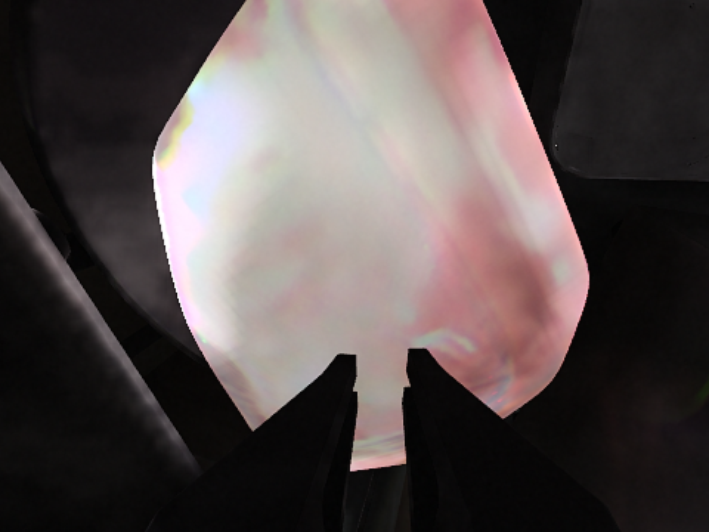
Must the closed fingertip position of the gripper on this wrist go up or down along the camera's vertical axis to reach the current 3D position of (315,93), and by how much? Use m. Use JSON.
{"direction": "up", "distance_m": 0.073}

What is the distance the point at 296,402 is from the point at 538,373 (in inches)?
3.57

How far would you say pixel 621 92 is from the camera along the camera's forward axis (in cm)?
24.3

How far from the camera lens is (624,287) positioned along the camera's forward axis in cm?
36.3

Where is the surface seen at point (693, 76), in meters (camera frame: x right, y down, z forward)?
(0.314, -0.175, 0.218)

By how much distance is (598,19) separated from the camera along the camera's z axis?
0.231m

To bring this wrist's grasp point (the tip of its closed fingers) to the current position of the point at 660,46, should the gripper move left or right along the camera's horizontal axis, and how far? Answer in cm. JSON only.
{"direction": "right", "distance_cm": 26.9}

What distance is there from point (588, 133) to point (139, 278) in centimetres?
50.6

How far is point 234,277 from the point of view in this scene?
0.089 m

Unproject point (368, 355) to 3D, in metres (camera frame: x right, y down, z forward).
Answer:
(0.006, 0.028, 0.088)

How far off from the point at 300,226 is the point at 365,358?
0.045 metres

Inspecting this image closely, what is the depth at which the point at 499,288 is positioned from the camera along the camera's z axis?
79mm

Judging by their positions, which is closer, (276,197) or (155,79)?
(276,197)

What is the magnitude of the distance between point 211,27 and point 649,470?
1.956 ft

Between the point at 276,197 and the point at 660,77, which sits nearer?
the point at 276,197

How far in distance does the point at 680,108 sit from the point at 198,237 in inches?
16.27

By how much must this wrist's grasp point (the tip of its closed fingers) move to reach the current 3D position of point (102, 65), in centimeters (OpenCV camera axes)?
(-20.1, -18.4, 13.3)

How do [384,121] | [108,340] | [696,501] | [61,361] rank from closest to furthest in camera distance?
[384,121] < [61,361] < [108,340] < [696,501]

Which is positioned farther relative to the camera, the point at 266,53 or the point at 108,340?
the point at 108,340

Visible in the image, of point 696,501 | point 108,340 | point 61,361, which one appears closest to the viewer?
point 61,361

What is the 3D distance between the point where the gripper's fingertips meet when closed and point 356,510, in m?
0.295

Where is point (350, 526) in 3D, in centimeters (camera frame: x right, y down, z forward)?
(0.1, 26.4, 28.6)

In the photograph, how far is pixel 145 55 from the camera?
24.8cm

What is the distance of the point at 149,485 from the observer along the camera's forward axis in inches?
4.66

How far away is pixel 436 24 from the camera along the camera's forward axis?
6.3 centimetres

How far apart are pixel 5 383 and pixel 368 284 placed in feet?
0.305

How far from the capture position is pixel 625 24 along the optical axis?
0.224m
